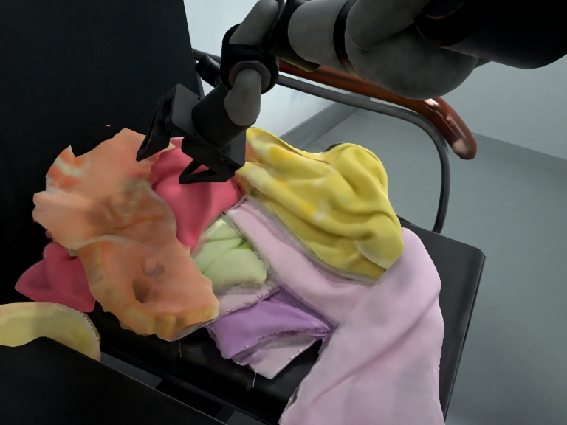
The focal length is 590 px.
- Need the farther of the surface at (x=536, y=382) and the purple towel at (x=255, y=325) from the camera.
- the surface at (x=536, y=382)
- How far is the surface at (x=390, y=342) from me, looking through this camera? In centimeters, please.
- 59.1 cm
- I'd like to know which is nearer the camera: the surface at (x=210, y=208) or the pale yellow towel at (x=50, y=316).
- the pale yellow towel at (x=50, y=316)
- How much distance separates the camera from the orange towel at (x=125, y=231)? In centimeters, please.
- 63.4 cm
- Out of the surface at (x=368, y=243) and the surface at (x=489, y=36), which one is the farther away?
- the surface at (x=368, y=243)
- How far does the camera sit from the surface at (x=511, y=20)? In centimeters, please.
- 27.4 cm
